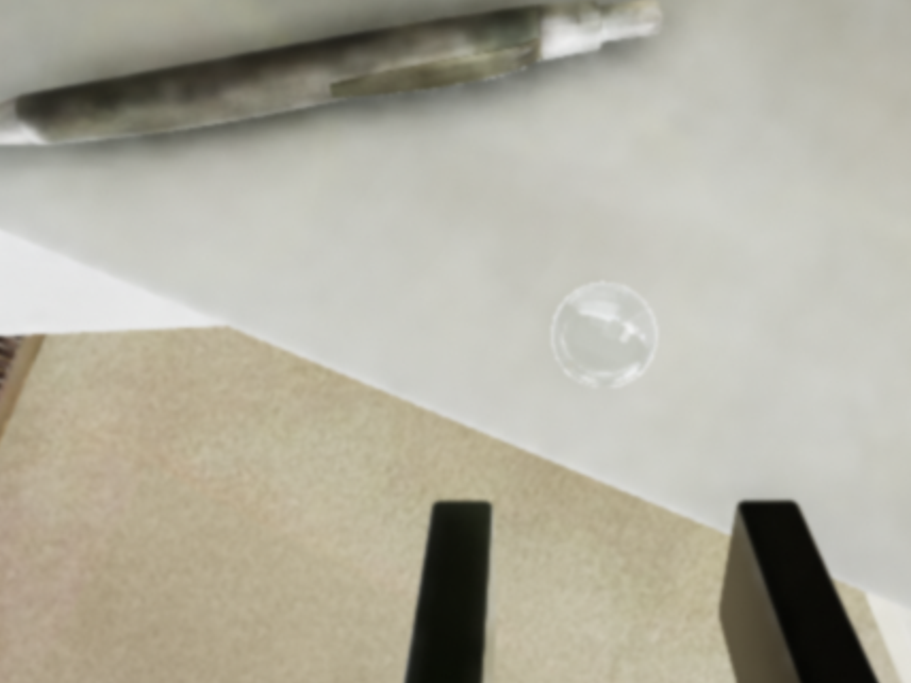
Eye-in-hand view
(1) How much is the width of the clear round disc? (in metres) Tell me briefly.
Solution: It's about 0.019 m across.
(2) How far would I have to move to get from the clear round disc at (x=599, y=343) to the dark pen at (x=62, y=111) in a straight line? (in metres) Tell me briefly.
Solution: 0.101 m or so.
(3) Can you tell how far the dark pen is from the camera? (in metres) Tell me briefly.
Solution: Somewhere near 0.123 m.
